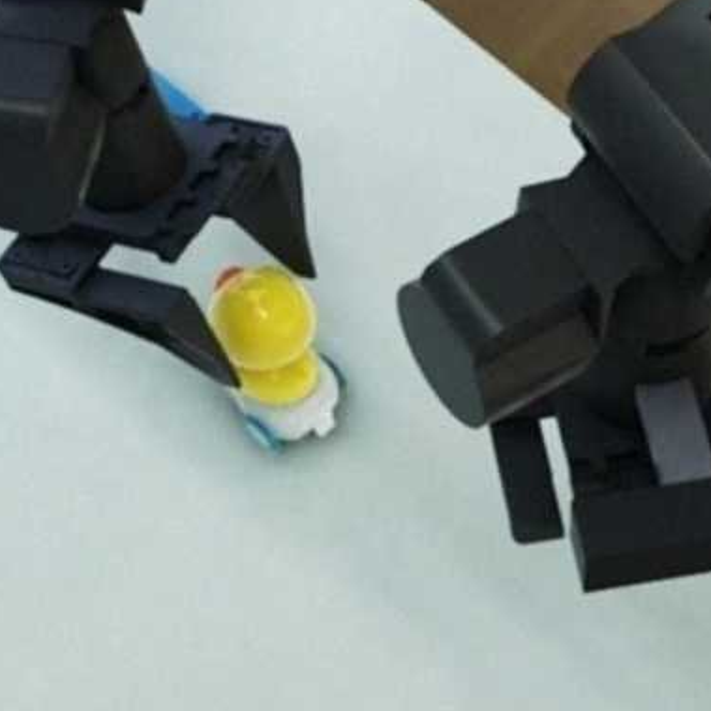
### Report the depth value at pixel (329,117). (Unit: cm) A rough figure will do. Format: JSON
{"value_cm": 112}

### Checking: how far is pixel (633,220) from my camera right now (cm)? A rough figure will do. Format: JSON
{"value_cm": 64}

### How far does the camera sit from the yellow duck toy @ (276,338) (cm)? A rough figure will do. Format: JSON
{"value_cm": 95}

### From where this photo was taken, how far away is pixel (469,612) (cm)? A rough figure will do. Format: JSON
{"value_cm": 100}

